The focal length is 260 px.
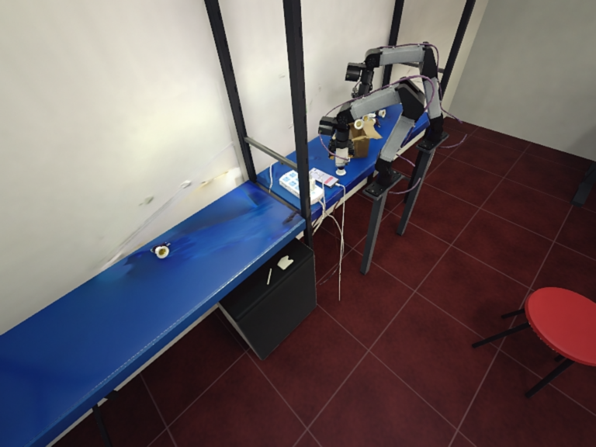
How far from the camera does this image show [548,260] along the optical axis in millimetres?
1776

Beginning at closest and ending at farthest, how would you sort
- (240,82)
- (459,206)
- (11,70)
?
(11,70)
(240,82)
(459,206)

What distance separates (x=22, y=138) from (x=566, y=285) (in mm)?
2668

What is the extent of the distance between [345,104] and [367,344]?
1276 mm

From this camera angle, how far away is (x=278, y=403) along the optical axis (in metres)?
1.359

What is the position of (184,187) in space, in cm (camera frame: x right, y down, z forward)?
(-47.7, -15.1, 110.3)

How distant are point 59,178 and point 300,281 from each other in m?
0.975

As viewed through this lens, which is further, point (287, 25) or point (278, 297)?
point (278, 297)

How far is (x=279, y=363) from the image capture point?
1481 millimetres

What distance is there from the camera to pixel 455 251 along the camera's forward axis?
1876 mm

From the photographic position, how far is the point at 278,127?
131.0 cm

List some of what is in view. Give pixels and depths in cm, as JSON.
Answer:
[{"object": "stool", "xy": [562, 326], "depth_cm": 107.3}]

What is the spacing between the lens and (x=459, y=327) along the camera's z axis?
5.046 ft

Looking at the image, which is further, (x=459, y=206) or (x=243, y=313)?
(x=459, y=206)

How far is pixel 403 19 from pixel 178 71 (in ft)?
4.722

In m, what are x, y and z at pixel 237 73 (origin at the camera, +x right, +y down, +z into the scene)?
(-0.235, -0.579, 1.015)

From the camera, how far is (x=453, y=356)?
144.0cm

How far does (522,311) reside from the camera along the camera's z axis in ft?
4.538
